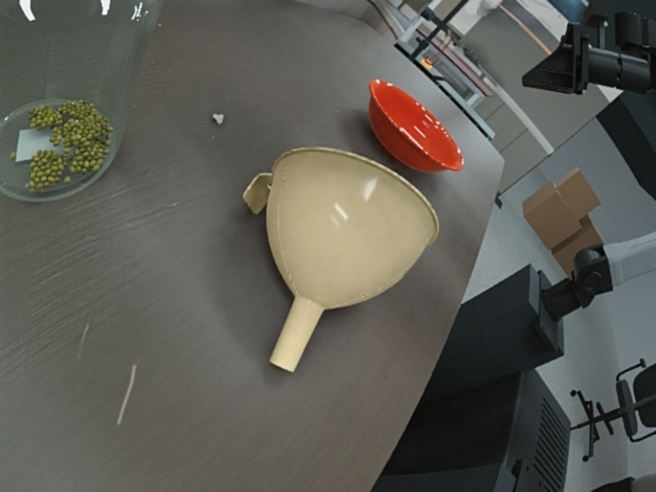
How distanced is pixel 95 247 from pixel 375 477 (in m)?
0.227

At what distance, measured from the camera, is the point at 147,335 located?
0.518ft

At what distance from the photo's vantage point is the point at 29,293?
126 millimetres

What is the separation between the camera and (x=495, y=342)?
21.42 inches

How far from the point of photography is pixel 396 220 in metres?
0.172

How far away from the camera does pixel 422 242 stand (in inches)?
7.58

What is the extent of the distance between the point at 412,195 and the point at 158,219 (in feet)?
0.520

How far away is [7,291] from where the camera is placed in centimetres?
11.8

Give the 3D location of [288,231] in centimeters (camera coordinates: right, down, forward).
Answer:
(-2.1, -0.8, 18.0)

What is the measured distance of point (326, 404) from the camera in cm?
19.6

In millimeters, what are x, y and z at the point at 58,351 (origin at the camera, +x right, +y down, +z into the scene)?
(-136, 53, 124)

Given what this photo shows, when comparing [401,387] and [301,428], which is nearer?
[301,428]

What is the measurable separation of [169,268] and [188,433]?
0.097 metres

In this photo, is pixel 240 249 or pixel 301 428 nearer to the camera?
pixel 301 428

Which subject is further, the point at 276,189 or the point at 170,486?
the point at 276,189

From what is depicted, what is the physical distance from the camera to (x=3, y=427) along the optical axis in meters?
0.085

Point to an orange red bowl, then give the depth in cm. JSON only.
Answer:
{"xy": [414, 138], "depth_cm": 49.3}

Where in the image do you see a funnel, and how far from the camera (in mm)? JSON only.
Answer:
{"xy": [372, 219], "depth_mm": 168}

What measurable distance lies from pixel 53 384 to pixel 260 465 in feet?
0.383
